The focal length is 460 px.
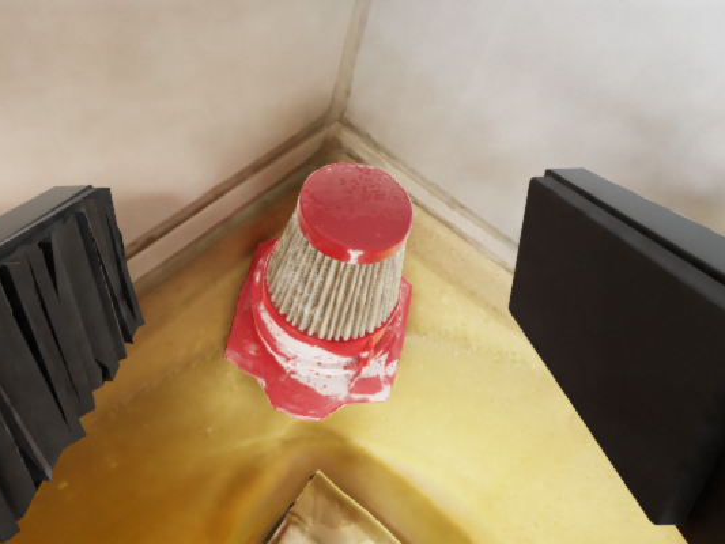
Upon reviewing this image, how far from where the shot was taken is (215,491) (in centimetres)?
30.5

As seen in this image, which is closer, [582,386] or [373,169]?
[582,386]

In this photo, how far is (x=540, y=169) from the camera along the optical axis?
23.5 centimetres

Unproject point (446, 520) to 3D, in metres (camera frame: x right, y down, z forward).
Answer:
(0.063, 0.189, 0.353)

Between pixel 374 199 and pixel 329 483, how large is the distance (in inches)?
8.36

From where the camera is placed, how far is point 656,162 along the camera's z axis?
0.20m

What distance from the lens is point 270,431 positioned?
308mm

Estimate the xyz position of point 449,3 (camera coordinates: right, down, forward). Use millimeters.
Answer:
(40, -123, 213)

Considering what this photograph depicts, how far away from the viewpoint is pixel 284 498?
1.103 feet

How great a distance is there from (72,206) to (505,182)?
8.88 inches

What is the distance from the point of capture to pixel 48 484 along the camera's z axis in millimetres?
205

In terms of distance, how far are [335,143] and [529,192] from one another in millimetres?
247

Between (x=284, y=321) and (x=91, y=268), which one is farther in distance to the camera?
(x=284, y=321)

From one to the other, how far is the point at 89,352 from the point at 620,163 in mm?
220

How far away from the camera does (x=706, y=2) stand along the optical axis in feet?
0.53

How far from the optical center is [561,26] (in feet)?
0.63

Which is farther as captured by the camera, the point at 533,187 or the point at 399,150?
the point at 399,150
